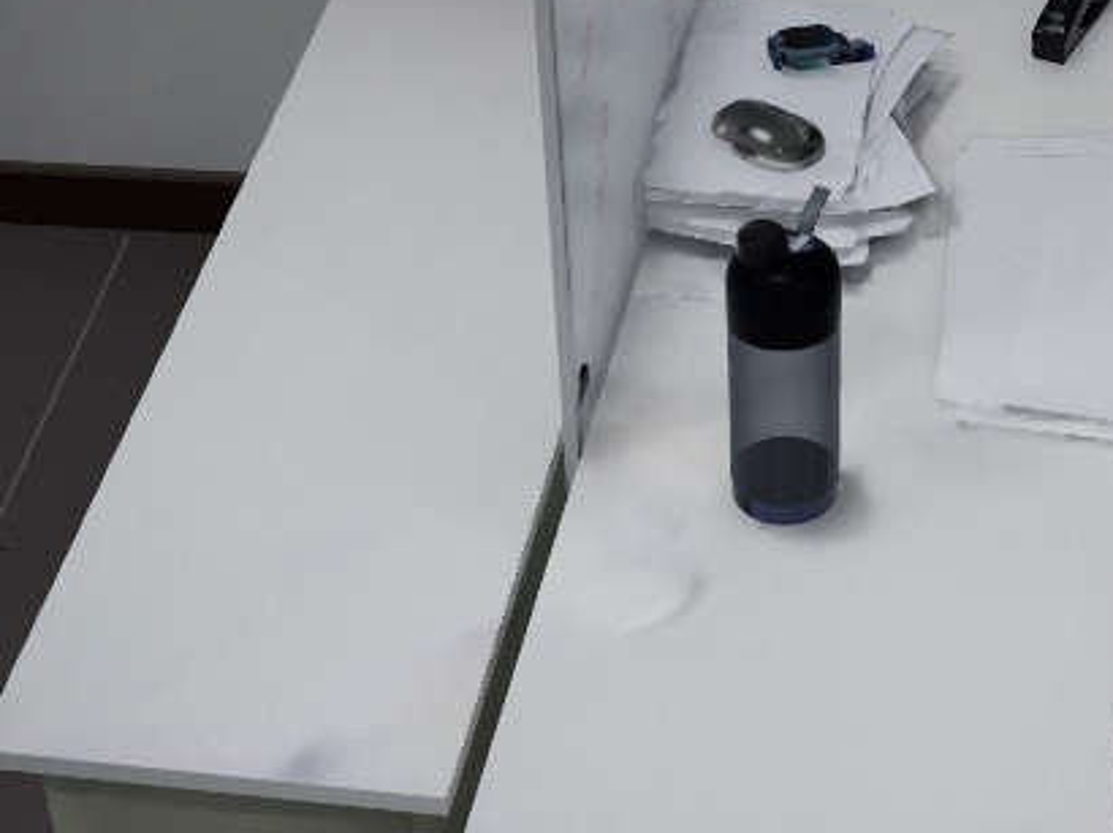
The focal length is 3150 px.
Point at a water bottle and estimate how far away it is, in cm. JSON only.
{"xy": [788, 443], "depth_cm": 210.6}
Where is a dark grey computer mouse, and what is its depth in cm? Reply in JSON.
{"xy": [756, 139], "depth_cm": 238.8}
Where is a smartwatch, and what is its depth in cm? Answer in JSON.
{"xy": [796, 42], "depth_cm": 249.0}
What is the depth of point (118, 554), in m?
2.147
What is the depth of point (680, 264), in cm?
239.8
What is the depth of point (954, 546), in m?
2.134
